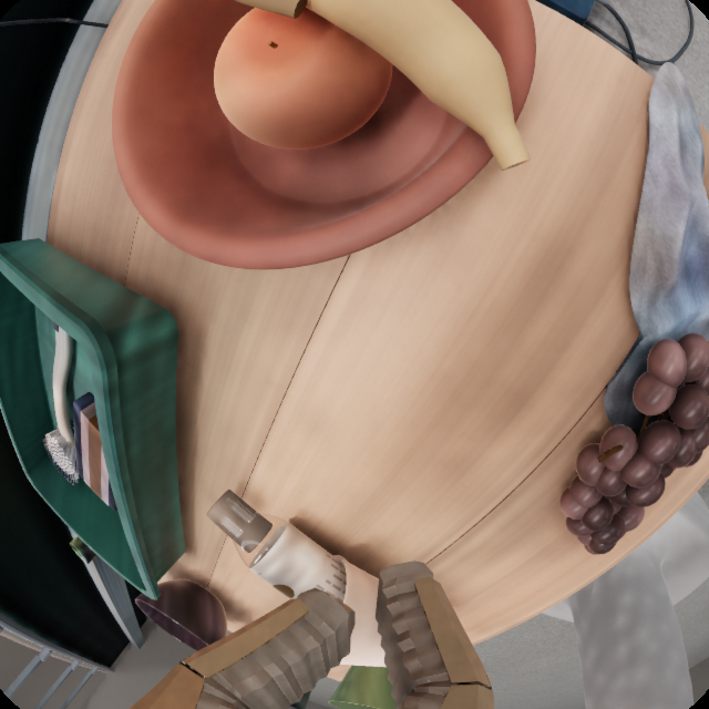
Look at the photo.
lens-to-spot at pixel (x=204, y=266) distance: 7 in.
the white brush at pixel (x=64, y=450) z distance from camera: 11 in.
lens-to-dark purple grapes at pixel (x=644, y=466) distance: 5 in.
depth reading for the spot at pixel (x=511, y=548): 8 in.
lens-to-spot at pixel (x=194, y=242) distance: 4 in.
